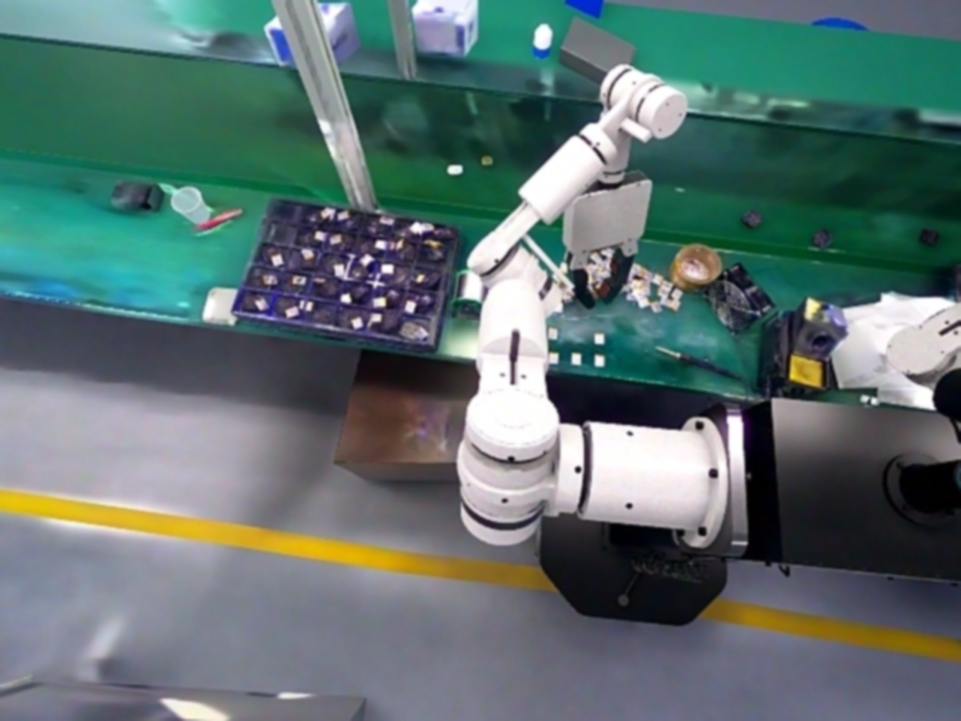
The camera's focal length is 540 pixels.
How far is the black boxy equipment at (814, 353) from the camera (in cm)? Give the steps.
True span ~ 17.6 cm
Opposite edges: (807, 388), (826, 303)
Apparent span = sqrt((826 - 807)**2 + (388 - 303)**2) = 87 px
Depth = focal length * true span / apparent span = 540 * 17.6 / 87 = 109.2 cm
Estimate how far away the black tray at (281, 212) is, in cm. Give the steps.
True span ~ 45.1 cm
Opposite edges: (249, 256), (450, 290)
Apparent span = sqrt((450 - 249)**2 + (290 - 256)**2) = 204 px
Depth = focal length * true span / apparent span = 540 * 45.1 / 204 = 119.4 cm
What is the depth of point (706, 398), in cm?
191.6
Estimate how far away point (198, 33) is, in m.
1.469
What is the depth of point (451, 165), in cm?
133.5
